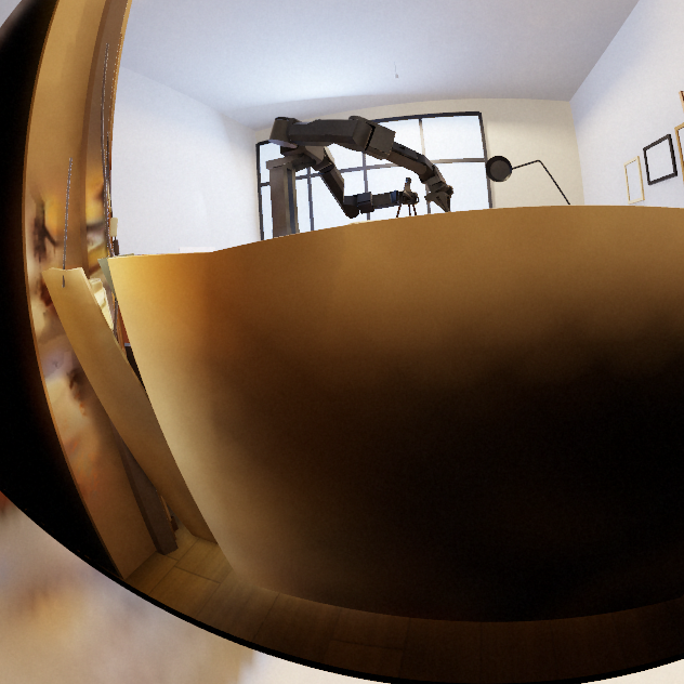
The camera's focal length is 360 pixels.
the spot at (169, 546) range from camera: 81.3cm
straight-line distance the spot at (196, 568) to the spot at (153, 525): 16.3cm
sensor-to-spot at (80, 210) distance: 61.5cm
the spot at (94, 207) z distance from camera: 62.3cm
the spot at (196, 568)/the spot at (332, 132) farther from lens: The spot at (332, 132)
distance from camera to the spot at (10, 289): 55.8cm
dist the spot at (80, 210) to the spot at (10, 289): 24.7cm
the spot at (153, 525) z-depth: 77.9cm
